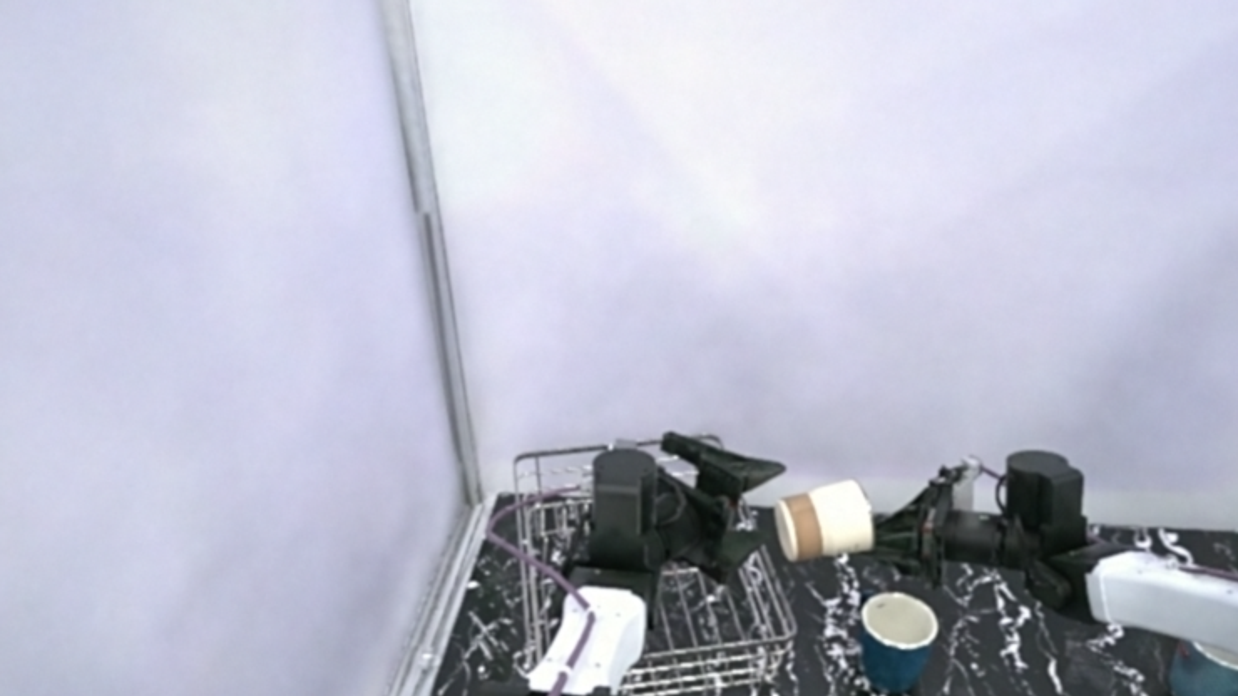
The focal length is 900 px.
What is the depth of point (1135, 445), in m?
1.300
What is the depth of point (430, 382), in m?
1.273
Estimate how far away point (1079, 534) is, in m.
0.880
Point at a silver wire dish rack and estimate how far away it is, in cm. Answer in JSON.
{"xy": [700, 651], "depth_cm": 100.0}
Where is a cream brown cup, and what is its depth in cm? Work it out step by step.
Position in the image: (818, 514)
Opposite edges: (777, 531), (871, 512)
Size in pixels = sqrt((871 - 777)^2 + (531 - 512)^2) = 96 px
Real size: about 10.5 cm
Distance = focal length * real size / size in pixels = 900 * 10.5 / 96 = 98.4 cm
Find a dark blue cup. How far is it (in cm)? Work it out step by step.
Position in the image: (899, 661)
Opposite edges: (897, 593), (897, 692)
Size in pixels = 692 - 593 = 99 px
Real size: about 11.5 cm
Distance = focal length * real size / size in pixels = 900 * 11.5 / 99 = 104.5 cm
